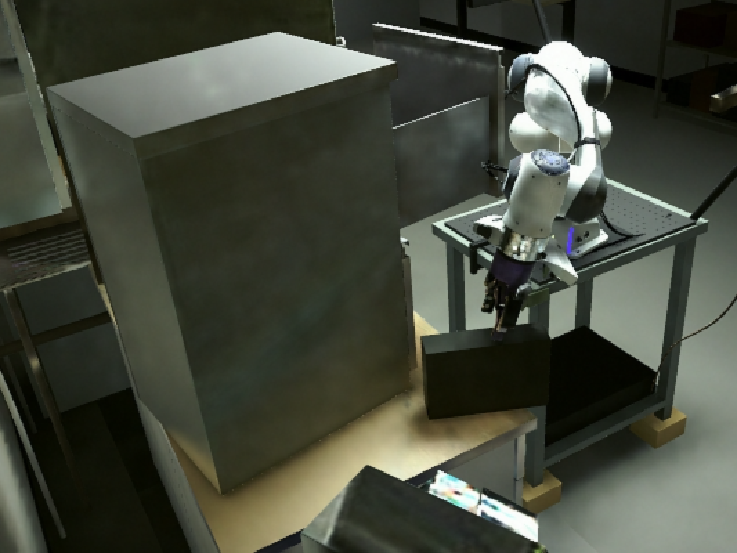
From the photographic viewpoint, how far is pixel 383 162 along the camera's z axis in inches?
52.71

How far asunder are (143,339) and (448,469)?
24.27 inches

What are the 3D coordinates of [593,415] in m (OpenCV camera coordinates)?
(0.732, 0.451, 2.489)

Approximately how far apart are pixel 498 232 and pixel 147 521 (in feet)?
5.75

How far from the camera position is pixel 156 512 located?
256.0 centimetres

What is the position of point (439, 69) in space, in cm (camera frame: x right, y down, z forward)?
(14.3, -42.0, 156.0)

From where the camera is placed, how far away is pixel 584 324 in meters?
2.86

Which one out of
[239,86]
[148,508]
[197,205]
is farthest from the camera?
[148,508]

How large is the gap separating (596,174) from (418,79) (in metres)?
0.46

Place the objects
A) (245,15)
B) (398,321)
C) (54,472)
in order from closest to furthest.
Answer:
(398,321)
(245,15)
(54,472)

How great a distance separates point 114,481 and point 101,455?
0.16 meters

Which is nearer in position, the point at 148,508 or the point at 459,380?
the point at 459,380

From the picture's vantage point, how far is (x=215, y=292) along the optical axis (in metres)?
1.22

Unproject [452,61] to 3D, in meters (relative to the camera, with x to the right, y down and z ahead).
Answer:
(0.167, -0.425, 1.519)

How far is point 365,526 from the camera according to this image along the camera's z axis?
0.87 meters

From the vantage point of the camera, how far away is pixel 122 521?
253.7cm

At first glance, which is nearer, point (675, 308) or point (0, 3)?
point (0, 3)

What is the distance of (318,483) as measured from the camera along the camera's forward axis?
139.7 centimetres

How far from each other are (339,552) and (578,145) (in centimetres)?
91.6

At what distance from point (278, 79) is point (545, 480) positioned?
168.8 centimetres

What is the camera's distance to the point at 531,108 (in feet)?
4.96

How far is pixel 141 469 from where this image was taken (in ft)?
9.00
